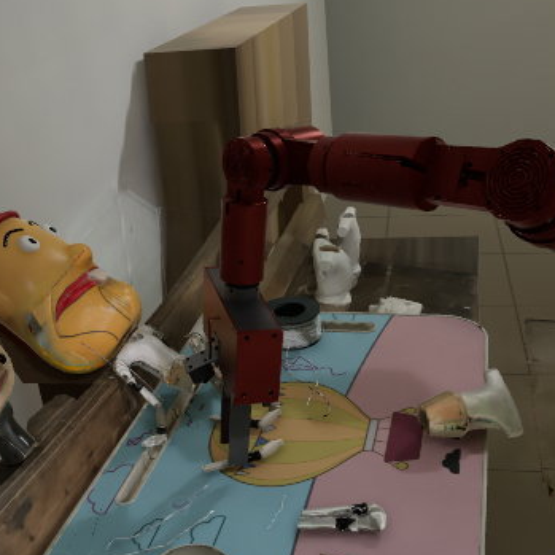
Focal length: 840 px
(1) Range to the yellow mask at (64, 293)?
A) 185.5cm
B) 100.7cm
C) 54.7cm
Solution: B
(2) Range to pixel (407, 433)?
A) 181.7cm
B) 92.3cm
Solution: B
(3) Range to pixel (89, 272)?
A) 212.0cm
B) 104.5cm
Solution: B
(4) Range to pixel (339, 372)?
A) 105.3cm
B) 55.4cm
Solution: A
